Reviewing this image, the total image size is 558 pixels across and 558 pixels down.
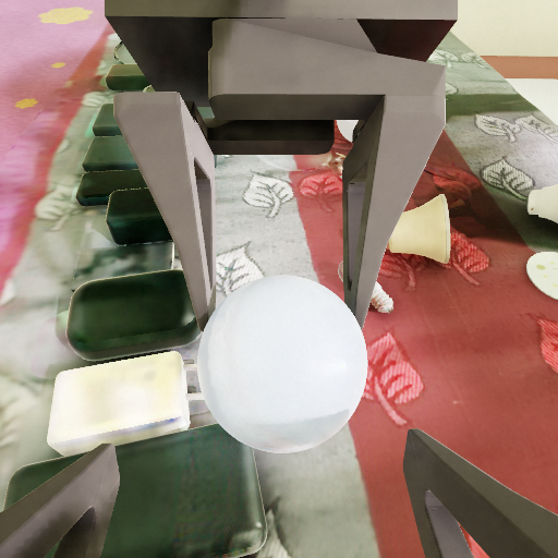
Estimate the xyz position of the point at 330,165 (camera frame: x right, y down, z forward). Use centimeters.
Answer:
(5.5, -12.2, 42.4)

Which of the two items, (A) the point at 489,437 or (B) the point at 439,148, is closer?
(A) the point at 489,437

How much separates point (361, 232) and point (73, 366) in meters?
0.23

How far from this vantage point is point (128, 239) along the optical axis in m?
0.33

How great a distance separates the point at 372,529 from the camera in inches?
8.28

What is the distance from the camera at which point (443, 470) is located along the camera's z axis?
85mm

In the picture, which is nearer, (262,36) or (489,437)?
(262,36)

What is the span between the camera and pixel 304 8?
114 mm

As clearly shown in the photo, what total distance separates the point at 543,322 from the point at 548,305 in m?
0.02

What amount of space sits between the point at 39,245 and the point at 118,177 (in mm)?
96

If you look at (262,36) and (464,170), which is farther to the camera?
(464,170)

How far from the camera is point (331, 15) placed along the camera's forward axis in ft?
0.38

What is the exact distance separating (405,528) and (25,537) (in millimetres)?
200

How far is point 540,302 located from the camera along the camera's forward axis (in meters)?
0.31

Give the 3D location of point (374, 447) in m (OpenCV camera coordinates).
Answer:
(0.057, 0.101, 0.238)

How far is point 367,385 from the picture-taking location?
26.5cm

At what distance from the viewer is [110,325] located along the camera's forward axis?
9.96 inches
